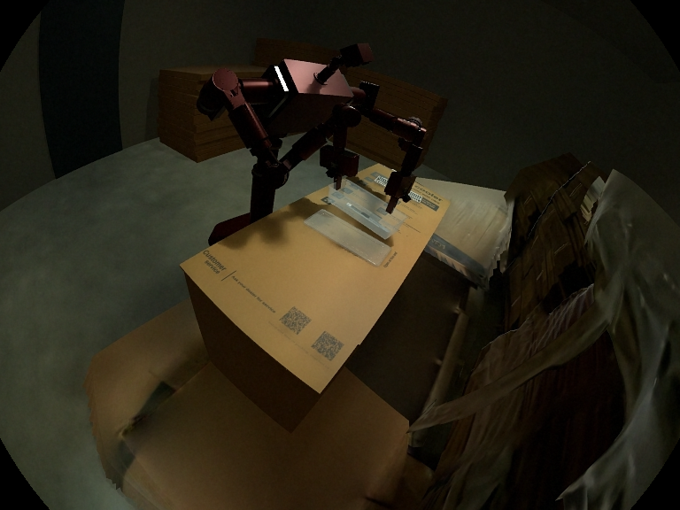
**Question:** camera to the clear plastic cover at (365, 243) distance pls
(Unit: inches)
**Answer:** 34.3 inches

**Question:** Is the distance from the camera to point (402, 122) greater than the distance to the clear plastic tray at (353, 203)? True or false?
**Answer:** false

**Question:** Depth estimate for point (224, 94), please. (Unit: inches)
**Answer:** 23.8 inches

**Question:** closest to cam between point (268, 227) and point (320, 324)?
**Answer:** point (320, 324)

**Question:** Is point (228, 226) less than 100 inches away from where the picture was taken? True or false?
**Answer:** true

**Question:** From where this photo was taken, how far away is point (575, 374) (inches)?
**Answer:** 15.0 inches

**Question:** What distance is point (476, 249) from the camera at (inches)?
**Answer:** 80.4 inches

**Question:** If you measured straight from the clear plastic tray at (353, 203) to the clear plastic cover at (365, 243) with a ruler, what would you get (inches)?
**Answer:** 5.7 inches

